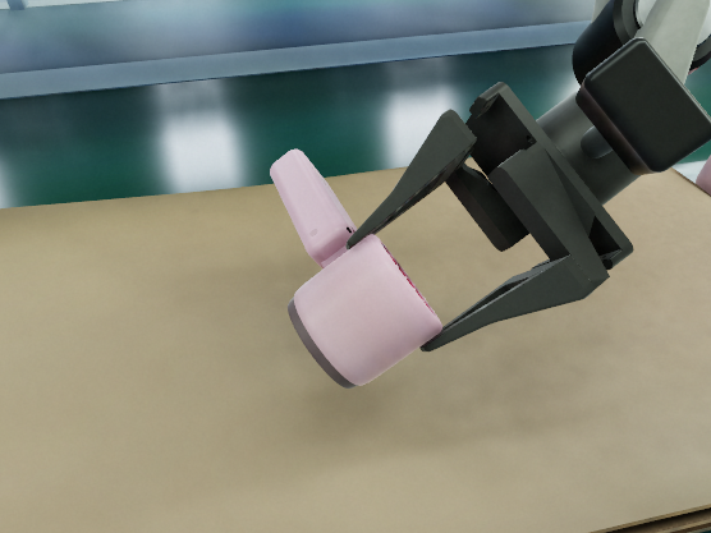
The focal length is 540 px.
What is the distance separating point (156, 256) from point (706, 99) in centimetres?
77.6

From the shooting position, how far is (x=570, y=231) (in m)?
0.249

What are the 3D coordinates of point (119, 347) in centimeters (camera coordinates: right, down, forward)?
(-16.6, 5.7, 38.0)

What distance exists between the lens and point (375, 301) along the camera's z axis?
245 millimetres

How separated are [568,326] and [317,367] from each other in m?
0.183

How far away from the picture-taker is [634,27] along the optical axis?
274 mm

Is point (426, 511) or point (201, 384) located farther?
point (201, 384)

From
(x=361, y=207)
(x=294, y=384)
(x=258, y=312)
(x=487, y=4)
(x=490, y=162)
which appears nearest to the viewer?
(x=490, y=162)

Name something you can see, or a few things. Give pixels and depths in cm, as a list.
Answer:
- pink fan [380, 307]: 24.5 cm

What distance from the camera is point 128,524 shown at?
28.1cm

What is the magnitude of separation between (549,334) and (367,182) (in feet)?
0.810

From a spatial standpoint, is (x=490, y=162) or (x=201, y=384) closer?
(x=490, y=162)

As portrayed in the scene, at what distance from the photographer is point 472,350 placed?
0.377m

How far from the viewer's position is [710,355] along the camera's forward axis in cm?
36.7

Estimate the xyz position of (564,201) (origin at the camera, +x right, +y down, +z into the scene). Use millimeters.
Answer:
(96, -30, 251)

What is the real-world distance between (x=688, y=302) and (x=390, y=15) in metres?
0.925

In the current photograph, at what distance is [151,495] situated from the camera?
29.4cm

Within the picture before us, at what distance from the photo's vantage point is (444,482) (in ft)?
0.971
